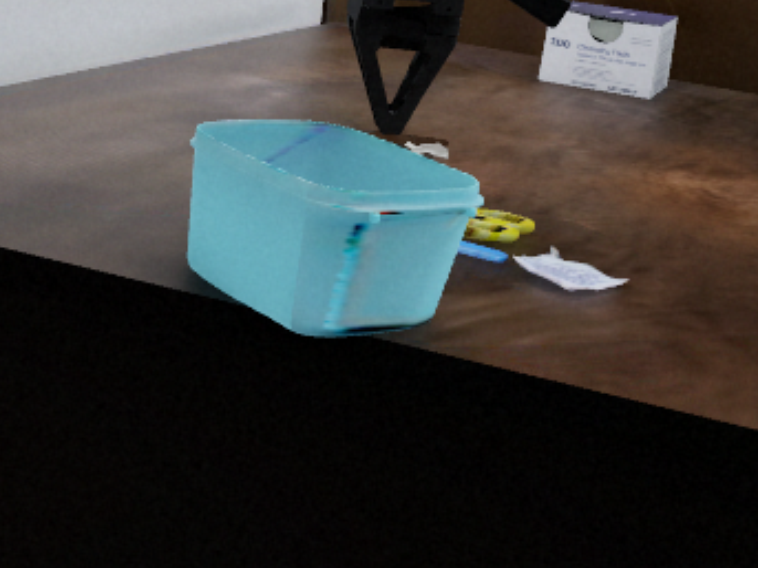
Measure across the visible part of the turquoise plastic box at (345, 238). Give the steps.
True span: about 12.8 cm
Edges: (192, 177), (446, 278)
Span in pixels = sqrt((446 - 192)^2 + (278 - 177)^2) = 273 px
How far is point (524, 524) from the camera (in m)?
0.743
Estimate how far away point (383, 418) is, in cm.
76.0
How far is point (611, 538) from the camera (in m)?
0.730
